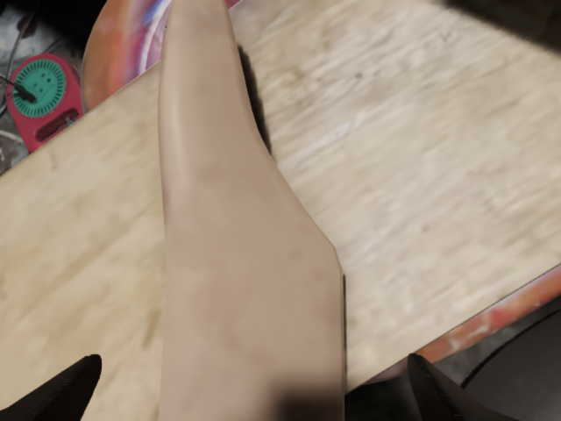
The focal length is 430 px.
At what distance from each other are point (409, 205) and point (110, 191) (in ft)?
0.45

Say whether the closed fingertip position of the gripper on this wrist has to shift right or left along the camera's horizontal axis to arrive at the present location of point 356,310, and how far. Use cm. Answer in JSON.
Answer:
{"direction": "right", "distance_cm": 3.8}

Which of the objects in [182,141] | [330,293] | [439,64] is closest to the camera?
[182,141]

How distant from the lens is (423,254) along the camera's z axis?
17.0 centimetres

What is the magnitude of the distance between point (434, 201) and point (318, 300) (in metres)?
0.06

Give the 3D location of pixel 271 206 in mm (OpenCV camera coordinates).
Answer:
(-3, -1, 147)

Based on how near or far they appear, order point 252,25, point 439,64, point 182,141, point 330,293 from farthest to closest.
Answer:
1. point 252,25
2. point 439,64
3. point 330,293
4. point 182,141

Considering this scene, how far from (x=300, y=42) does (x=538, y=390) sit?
392 mm

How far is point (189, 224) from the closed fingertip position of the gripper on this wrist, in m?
0.04

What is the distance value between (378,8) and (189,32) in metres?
0.09

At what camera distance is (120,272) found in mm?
195

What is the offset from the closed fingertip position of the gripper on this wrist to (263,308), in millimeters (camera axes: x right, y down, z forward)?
(2, -10, 7)

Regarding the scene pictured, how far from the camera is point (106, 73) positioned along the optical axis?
0.23 meters

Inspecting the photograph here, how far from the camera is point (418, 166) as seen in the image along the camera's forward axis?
0.17 m

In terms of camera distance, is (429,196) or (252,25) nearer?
(429,196)

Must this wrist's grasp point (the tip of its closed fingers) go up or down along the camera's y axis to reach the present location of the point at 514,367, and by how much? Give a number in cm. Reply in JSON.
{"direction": "down", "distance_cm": 12.7}

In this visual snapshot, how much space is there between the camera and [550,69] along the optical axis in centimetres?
16.9

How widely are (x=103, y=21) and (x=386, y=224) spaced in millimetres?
188

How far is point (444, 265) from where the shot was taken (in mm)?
167

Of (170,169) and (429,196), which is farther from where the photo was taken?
(429,196)

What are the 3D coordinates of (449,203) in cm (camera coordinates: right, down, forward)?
(6.7, -0.3, 17.0)

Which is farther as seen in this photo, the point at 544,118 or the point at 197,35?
the point at 544,118

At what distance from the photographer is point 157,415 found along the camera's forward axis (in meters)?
0.18

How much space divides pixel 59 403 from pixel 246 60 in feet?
0.50

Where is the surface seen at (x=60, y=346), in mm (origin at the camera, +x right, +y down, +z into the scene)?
(-101, 62, 197)

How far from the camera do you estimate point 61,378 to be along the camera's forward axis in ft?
0.35

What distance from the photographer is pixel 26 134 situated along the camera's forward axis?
785 millimetres
